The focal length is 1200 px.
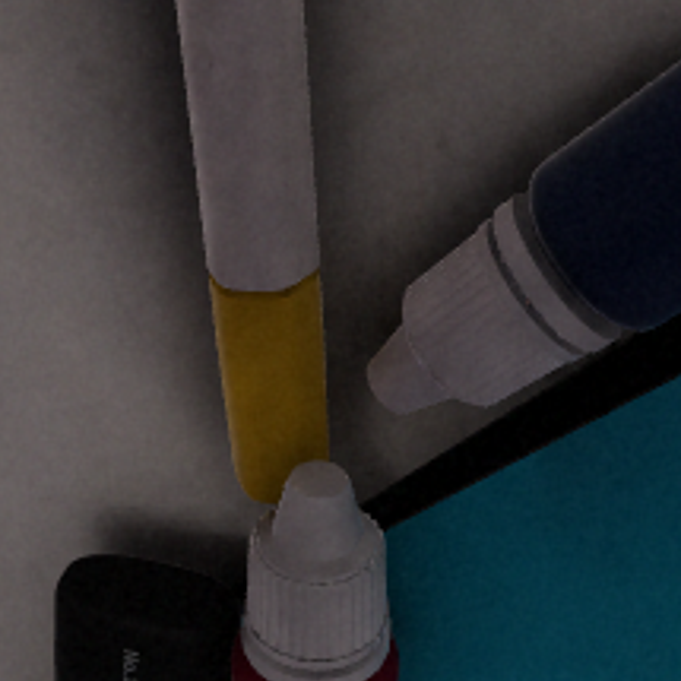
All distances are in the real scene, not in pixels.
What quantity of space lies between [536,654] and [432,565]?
19mm

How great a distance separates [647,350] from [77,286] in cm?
7.0

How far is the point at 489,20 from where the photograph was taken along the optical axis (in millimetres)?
125

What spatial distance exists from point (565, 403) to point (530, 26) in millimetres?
46

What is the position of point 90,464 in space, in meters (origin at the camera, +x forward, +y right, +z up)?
(0.165, -0.035, -0.017)

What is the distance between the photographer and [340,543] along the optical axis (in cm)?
13.5

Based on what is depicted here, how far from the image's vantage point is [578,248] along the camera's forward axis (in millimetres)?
115

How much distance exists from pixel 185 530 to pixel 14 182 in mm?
55

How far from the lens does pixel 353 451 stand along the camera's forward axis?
0.516ft

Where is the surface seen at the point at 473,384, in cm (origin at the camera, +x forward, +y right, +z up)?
(12.7, 1.4, -0.5)

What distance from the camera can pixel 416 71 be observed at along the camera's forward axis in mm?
129

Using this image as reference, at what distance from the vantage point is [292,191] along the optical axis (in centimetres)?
12.7

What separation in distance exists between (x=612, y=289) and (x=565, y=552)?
1.72 inches

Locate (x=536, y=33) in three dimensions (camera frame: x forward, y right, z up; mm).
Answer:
(125, 20, 32)

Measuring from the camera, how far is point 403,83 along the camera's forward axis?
130 millimetres

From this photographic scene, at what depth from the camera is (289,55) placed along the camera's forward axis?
120mm

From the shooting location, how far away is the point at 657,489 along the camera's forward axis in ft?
0.454
